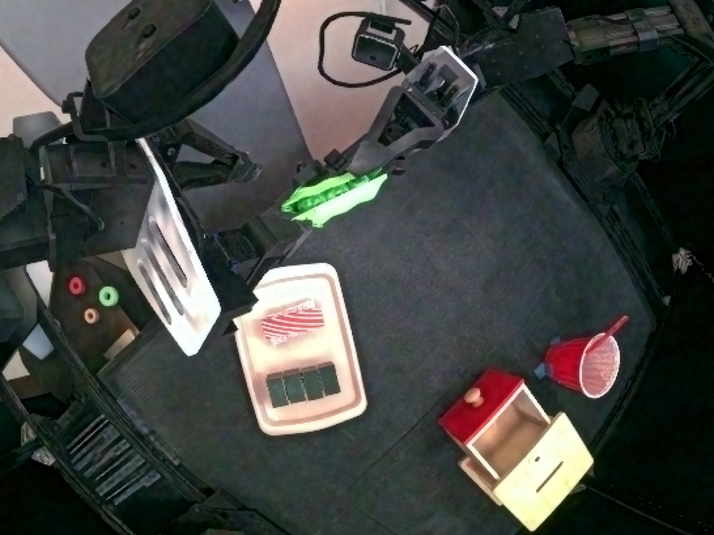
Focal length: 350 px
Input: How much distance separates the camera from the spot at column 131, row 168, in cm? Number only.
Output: 11.3
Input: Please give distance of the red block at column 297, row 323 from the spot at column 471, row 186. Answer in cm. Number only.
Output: 34.4
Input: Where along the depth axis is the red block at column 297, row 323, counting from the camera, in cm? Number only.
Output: 42.5
